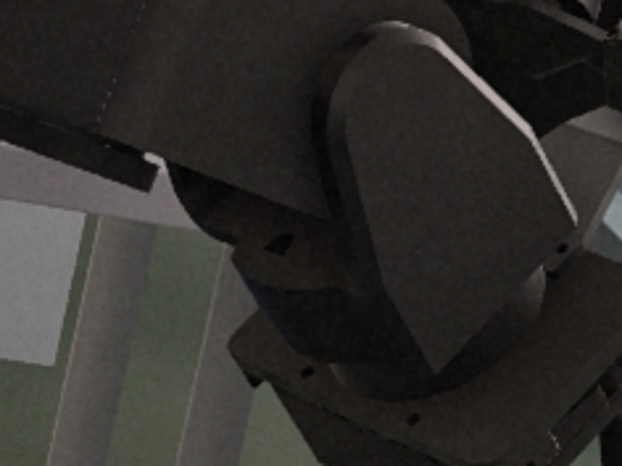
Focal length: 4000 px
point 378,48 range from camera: 88.7 cm
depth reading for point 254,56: 87.6 cm
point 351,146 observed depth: 88.8 cm
